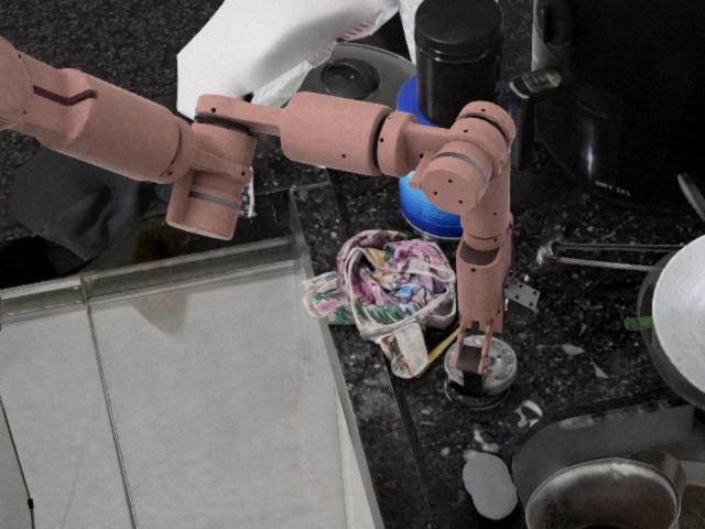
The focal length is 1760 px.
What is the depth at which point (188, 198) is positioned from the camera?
5.510 ft

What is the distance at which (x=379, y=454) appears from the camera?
70.67 inches

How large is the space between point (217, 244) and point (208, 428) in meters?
0.38

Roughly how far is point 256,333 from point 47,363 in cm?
26.9

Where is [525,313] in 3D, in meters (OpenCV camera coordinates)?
(0.176, 0.050, 1.790)

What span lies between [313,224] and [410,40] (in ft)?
1.03

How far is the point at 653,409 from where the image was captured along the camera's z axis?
6.208ft

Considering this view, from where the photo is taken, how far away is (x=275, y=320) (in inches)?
89.72

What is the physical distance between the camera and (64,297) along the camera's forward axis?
2.19 m

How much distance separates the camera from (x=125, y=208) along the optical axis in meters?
2.06

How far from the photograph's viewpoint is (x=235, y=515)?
2548 mm

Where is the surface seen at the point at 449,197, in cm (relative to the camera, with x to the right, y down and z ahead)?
(8.8, -6.0, 159.3)

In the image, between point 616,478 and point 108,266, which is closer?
point 616,478

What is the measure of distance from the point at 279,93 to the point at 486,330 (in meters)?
0.51

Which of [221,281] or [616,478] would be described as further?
[221,281]

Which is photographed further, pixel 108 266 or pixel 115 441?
pixel 115 441

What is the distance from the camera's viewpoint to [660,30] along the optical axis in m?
1.86
